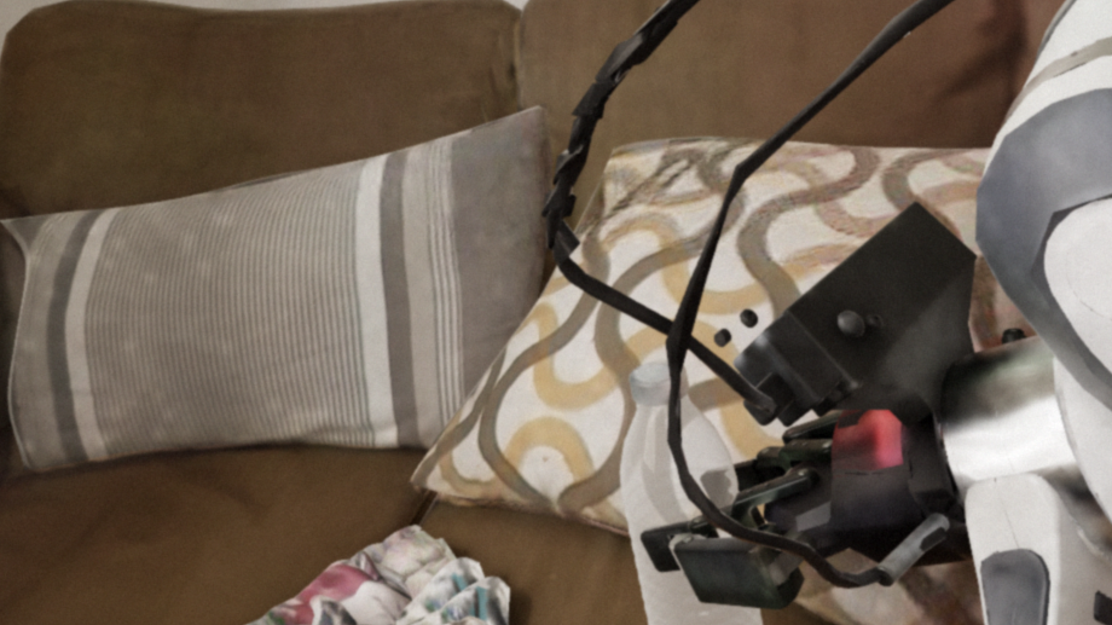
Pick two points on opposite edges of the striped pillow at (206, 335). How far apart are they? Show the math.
Real span ≈ 58.7 cm
Edge pixels: (8, 379), (543, 263)
Span in the image = √((543 − 8)² + (379 − 263)²) = 547 px
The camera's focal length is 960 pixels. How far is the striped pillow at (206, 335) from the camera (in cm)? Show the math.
Distance = focal length × real span ÷ span in the image = 960 × 58.7 ÷ 547 = 103.0 cm
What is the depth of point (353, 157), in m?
1.15
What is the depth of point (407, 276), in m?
0.93
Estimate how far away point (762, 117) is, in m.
1.05
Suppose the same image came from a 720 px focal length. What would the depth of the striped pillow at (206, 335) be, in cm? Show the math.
Distance = focal length × real span ÷ span in the image = 720 × 58.7 ÷ 547 = 77.3 cm
